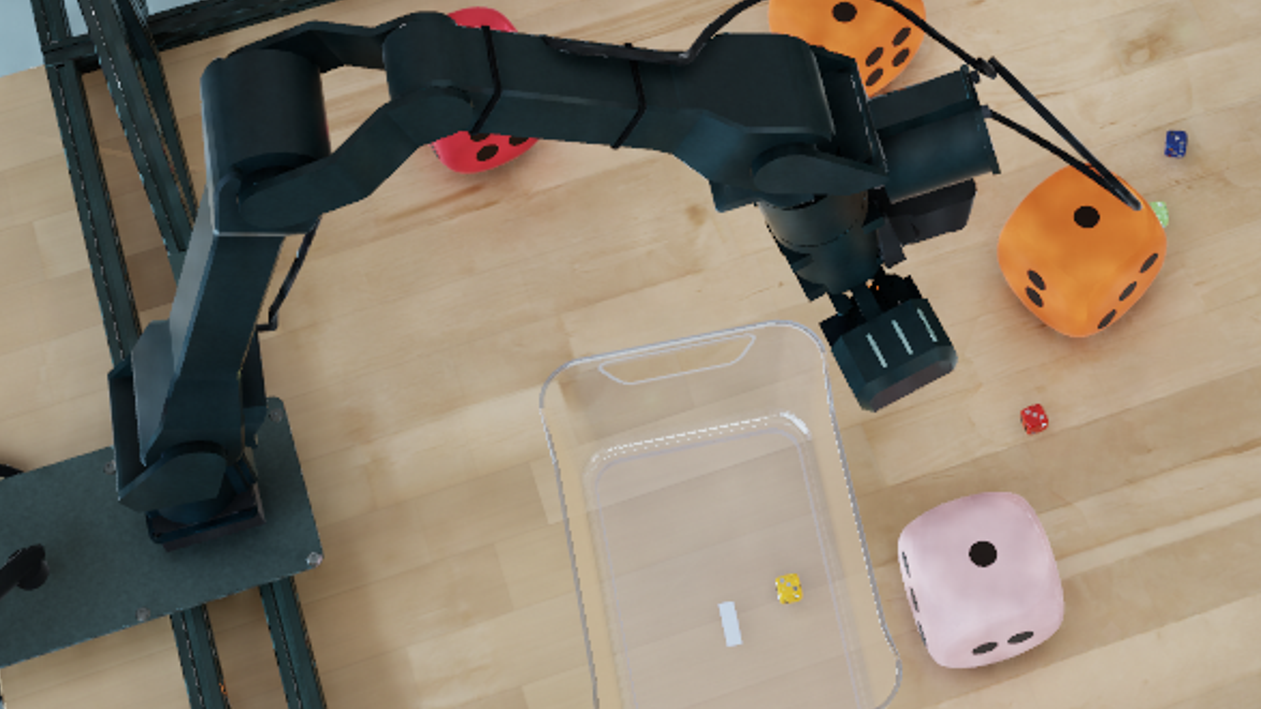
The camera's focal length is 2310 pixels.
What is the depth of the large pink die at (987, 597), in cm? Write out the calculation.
Real span ~ 10.1 cm
Edges: (955, 500), (1007, 657)
Span in pixels = sqrt((1007 - 955)**2 + (657 - 500)**2) = 165 px
Distance from the camera = focal length * real span / span in pixels = 2310 * 10.1 / 165 = 141.4 cm
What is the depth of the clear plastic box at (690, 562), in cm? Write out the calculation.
Real span ~ 17.0 cm
Edges: (576, 585), (863, 528)
Span in pixels = sqrt((863 - 576)**2 + (585 - 528)**2) = 293 px
Distance from the camera = focal length * real span / span in pixels = 2310 * 17.0 / 293 = 134.0 cm
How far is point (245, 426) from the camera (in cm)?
128.0
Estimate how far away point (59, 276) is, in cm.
153.0
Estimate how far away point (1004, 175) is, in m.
1.545
